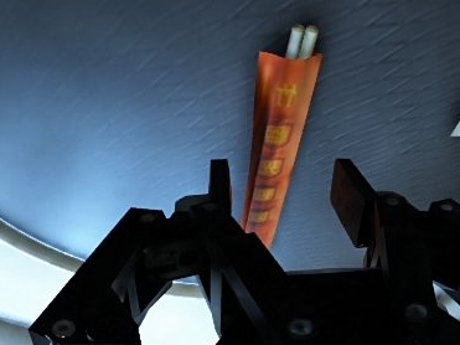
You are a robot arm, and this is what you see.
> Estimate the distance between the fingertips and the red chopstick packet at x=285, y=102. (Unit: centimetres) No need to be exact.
3 cm.
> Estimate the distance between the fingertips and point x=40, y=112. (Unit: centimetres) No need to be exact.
12 cm.
